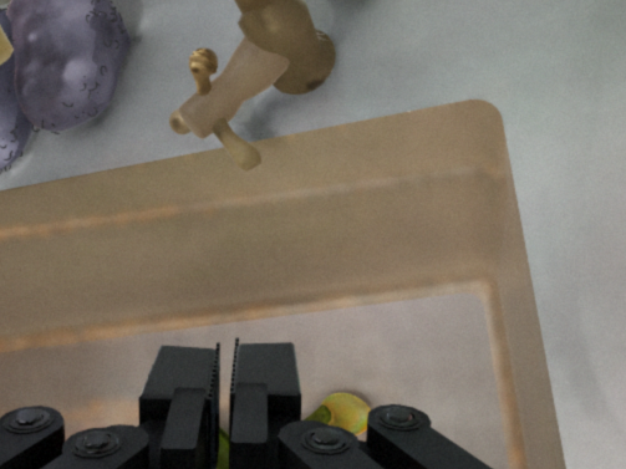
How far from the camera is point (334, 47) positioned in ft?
1.030

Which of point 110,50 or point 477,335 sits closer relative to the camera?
point 110,50

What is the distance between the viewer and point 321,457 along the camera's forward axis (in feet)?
0.265

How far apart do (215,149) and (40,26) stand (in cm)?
9.1

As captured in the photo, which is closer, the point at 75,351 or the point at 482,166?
the point at 482,166

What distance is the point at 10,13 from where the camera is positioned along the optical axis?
1.068 ft

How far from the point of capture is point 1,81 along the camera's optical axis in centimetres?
32.1

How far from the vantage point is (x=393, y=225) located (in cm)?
39.9

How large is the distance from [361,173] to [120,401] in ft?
0.850

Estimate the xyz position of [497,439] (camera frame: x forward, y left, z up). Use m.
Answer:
(0.441, -0.104, -0.116)

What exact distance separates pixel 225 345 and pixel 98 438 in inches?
16.70

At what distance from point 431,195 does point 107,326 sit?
266 millimetres

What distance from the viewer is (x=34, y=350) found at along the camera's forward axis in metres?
0.538

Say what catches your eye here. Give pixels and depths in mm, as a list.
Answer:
- brown tap handle [225, 133]: 287 mm
- brown branched fitting [275, 13]: 281 mm

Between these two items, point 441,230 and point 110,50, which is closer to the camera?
point 110,50

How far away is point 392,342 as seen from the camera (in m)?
0.474

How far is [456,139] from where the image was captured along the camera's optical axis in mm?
328

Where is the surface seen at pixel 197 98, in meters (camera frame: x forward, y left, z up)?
(0.286, 0.044, 0.051)
